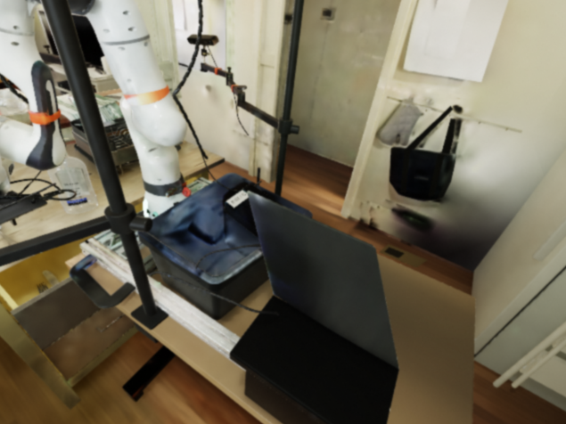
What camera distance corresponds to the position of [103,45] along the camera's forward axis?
0.610 meters

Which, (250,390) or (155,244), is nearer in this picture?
(250,390)

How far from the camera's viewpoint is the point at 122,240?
0.558 metres

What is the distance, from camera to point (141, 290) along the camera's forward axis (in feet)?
2.148

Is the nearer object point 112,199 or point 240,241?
point 112,199

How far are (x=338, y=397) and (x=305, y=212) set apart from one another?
1.479ft

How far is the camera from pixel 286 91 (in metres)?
0.826

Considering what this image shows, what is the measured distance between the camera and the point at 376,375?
20.18 inches

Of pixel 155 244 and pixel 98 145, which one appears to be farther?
pixel 155 244

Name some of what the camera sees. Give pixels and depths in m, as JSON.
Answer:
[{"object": "plate rack", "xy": [132, 155], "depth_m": 1.183}, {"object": "laptop", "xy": [342, 328], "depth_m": 0.549}]

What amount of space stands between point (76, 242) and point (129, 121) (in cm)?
71.0

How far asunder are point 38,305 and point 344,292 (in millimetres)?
844

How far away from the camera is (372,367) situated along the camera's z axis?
1.714 feet

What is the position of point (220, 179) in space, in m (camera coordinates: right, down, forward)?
(-0.200, -0.106, 0.899)

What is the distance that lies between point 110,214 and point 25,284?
2.662ft

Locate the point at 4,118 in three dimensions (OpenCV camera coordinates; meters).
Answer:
(-0.657, -0.223, 0.656)

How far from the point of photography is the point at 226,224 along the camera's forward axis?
0.738 meters

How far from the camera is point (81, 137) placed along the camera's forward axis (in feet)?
3.849
